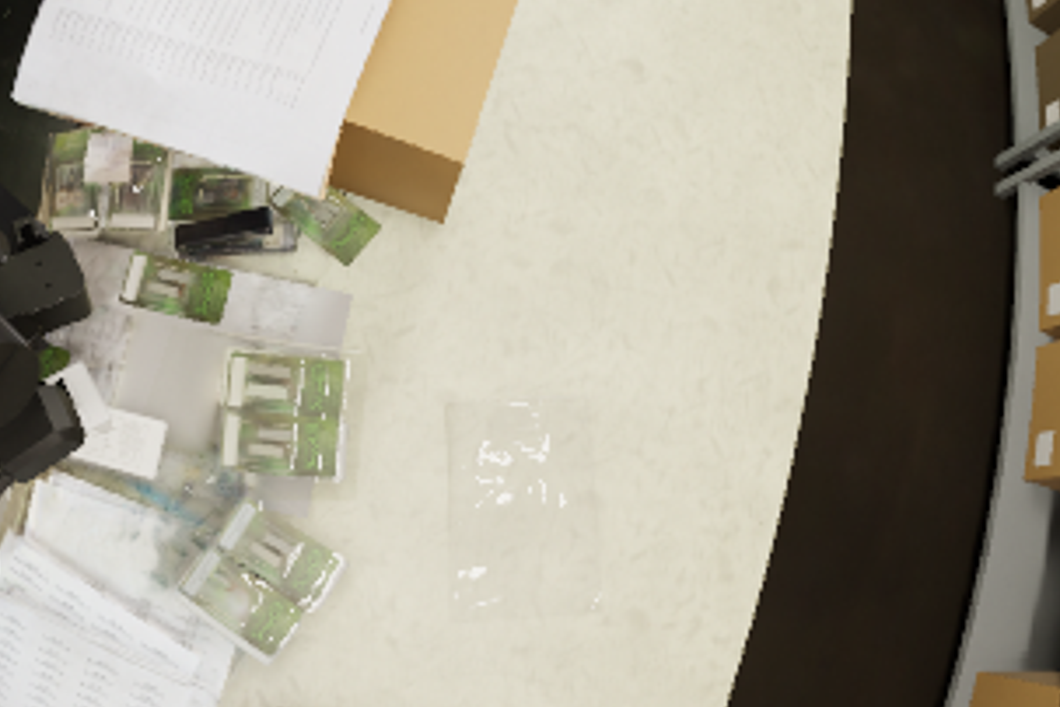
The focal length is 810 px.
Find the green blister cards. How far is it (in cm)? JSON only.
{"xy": [225, 397], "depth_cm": 69.8}
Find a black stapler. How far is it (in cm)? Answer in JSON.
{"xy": [190, 243], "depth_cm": 73.7}
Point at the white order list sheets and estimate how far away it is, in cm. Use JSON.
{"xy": [162, 29], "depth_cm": 64.1}
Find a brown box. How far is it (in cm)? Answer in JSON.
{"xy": [397, 134], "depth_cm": 64.5}
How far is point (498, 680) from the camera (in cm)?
69.4
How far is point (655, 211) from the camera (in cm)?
82.5
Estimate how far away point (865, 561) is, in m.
1.75
